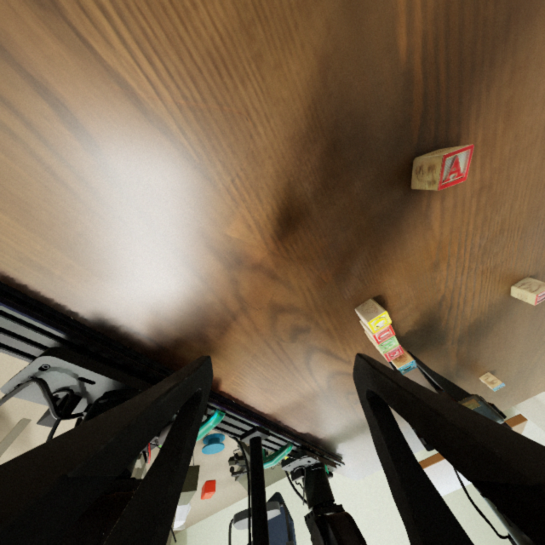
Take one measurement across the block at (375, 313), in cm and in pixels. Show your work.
True size ≈ 3.2 cm
Edge pixels: (363, 322), (383, 308)
Size in the image = √((383 − 363)² + (322 − 308)²) = 24 px
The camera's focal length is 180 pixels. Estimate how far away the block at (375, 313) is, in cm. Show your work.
Distance = focal length × true size ÷ size in the image = 180 × 3.2 ÷ 24 = 24.0 cm
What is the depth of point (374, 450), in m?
0.603
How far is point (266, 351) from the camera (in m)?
0.270
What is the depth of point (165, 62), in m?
0.119
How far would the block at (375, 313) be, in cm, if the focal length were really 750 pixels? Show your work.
Distance = focal length × true size ÷ size in the image = 750 × 3.2 ÷ 24 = 100.0 cm
